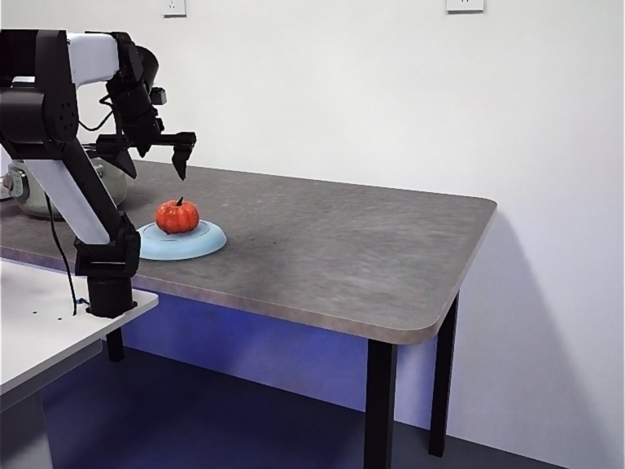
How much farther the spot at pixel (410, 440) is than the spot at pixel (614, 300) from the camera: 0.29 metres.
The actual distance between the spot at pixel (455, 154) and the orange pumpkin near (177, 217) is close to 0.75 metres.
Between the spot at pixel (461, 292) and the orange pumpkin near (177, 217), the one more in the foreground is the orange pumpkin near (177, 217).
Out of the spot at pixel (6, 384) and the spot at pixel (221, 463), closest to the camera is the spot at pixel (6, 384).
